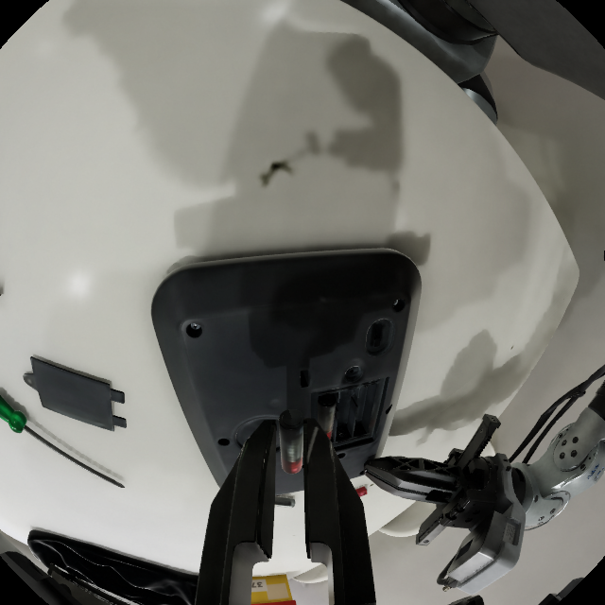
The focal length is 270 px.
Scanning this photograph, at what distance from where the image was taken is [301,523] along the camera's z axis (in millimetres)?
255

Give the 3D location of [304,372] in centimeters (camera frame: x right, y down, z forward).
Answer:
(0.1, 3.6, 13.4)

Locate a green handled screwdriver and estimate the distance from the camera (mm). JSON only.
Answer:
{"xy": [18, 421], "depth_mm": 107}

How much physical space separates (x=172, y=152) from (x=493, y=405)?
0.363m

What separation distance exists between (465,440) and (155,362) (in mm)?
337

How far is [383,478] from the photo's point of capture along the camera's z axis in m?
0.161

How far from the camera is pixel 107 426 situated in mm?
135

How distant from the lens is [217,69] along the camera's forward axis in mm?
82

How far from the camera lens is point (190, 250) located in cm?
11.2

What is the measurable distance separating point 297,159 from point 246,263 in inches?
1.99

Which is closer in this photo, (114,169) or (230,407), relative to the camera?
(114,169)

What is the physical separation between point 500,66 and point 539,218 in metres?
0.861

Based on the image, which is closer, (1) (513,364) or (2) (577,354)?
(1) (513,364)

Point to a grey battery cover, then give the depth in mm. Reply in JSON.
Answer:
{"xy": [61, 384], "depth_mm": 116}

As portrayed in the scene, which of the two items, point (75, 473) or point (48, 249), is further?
point (75, 473)

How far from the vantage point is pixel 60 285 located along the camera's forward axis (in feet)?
0.327

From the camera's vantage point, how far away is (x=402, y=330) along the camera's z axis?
0.424 feet

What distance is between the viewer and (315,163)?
0.357 feet

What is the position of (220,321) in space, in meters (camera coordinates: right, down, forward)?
(-0.033, 0.008, 0.105)
